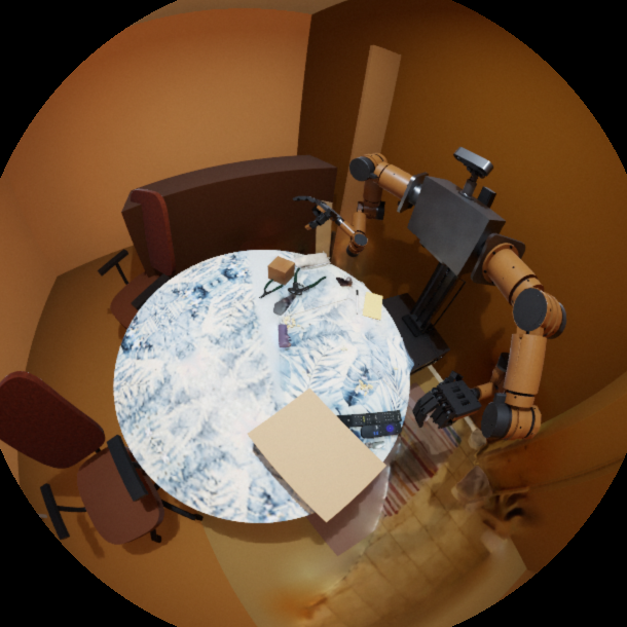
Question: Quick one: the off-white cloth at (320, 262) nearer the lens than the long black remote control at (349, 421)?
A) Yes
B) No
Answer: B)

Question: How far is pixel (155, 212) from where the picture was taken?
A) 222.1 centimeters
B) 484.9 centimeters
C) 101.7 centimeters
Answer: C)

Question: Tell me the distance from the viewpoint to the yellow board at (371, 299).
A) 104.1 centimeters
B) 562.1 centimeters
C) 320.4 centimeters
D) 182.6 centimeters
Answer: A)

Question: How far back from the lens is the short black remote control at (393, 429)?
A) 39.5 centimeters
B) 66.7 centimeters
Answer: B)

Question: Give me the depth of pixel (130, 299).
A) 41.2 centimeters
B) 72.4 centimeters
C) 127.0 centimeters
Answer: C)

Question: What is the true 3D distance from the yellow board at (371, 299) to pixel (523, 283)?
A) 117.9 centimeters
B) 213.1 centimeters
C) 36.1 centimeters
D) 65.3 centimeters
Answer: D)

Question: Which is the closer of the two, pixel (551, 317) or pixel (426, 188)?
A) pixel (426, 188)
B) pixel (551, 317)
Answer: B)

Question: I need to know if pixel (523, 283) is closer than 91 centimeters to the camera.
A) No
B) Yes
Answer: B)

